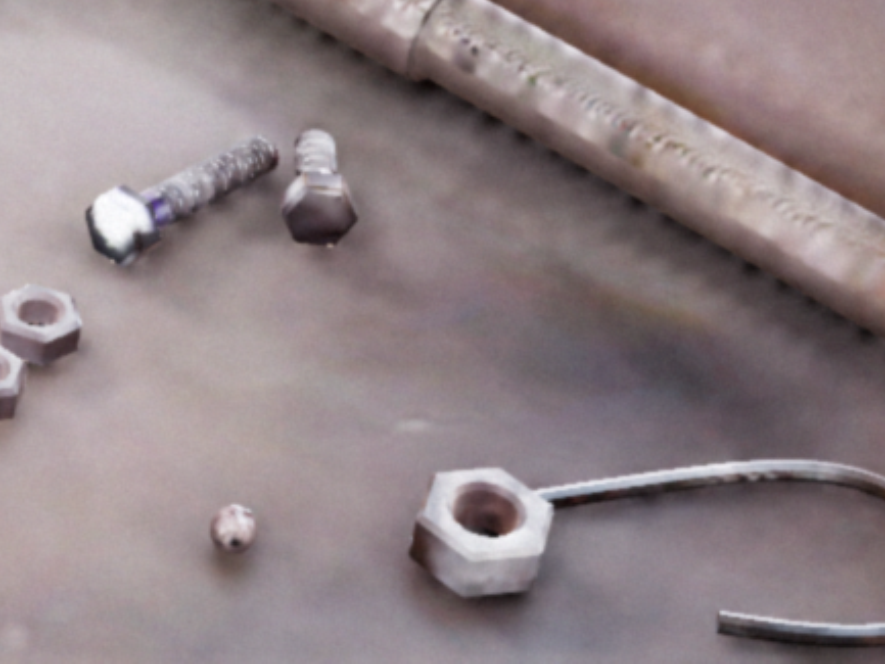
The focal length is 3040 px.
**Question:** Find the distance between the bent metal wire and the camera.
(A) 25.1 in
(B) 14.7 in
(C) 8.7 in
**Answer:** (B) 14.7 in

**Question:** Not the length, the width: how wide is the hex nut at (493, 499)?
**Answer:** 0.6 in.

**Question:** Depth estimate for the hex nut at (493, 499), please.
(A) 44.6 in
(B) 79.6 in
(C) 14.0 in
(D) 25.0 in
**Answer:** (C) 14.0 in

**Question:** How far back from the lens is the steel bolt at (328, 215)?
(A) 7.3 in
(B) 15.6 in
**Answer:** (B) 15.6 in

